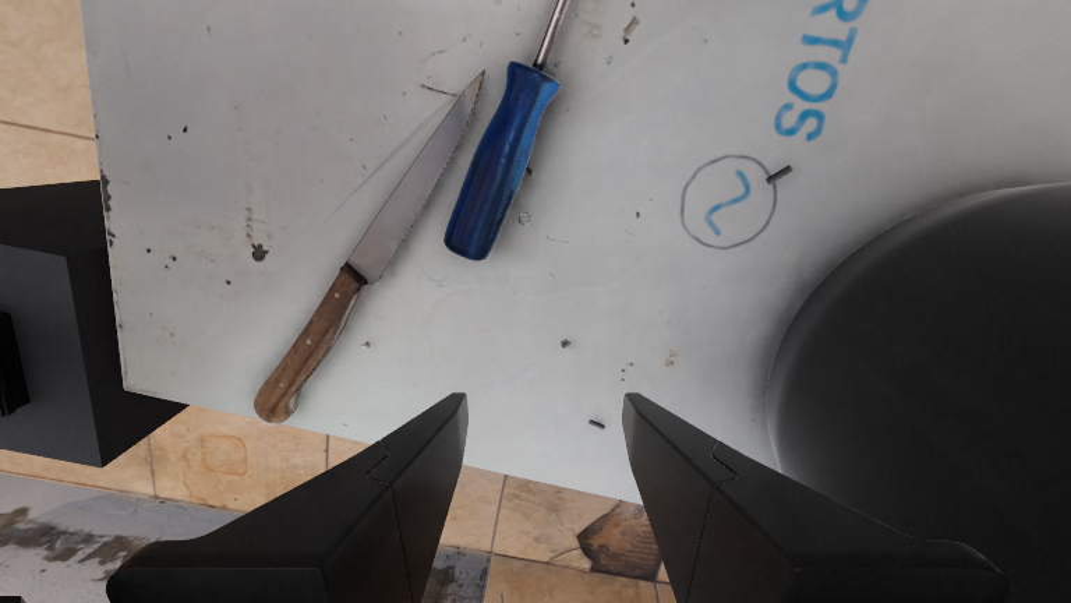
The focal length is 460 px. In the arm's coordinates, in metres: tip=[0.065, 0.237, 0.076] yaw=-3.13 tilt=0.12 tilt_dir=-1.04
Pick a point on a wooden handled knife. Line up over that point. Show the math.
Wooden handled knife: pixel (413, 183)
Going straight down, the gripper lands at: (554, 287)
Gap right in the image ≈ -0.065 m
Gap up in the image ≈ 0.051 m
Image right, in the arm's axes = (cos(yaw), sin(yaw)) = (cos(-3.13), sin(-3.13)) = (-1.000, -0.012)
Image up, in the arm's axes = (-sin(yaw), cos(yaw)) = (0.012, -1.000)
Move = gap right × image right + gap up × image up = -0.065 × (-1.000, -0.012) + 0.051 × (0.012, -1.000) = (0.066, -0.050) m
New position = tip + move = (0.065, 0.237) + (0.066, -0.050) = (0.131, 0.187) m
Length of the move = √(0.066² + (-0.050)²) = 0.083 m
Lined up to begin with (within 0.02 m)? 0.083 ≥ 0.02, so no
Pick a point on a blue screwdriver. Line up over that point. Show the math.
Blue screwdriver: pixel (492, 170)
Going straight down, the gripper lands at: (554, 287)
Gap right in the image ≈ -0.025 m
Gap up in the image ≈ 0.058 m
Image right, in the arm's axes = (cos(yaw), sin(yaw)) = (cos(-3.13), sin(-3.13)) = (-1.000, -0.012)
Image up, in the arm's axes = (-sin(yaw), cos(yaw)) = (0.012, -1.000)
Move = gap right × image right + gap up × image up = -0.025 × (-1.000, -0.012) + 0.058 × (0.012, -1.000) = (0.026, -0.058) m
New position = tip + move = (0.065, 0.237) + (0.026, -0.058) = (0.091, 0.179) m
Length of the move = √(0.026² + (-0.058)²) = 0.064 m
Lined up to begin with (within 0.02 m)? 0.064 ≥ 0.02, so no
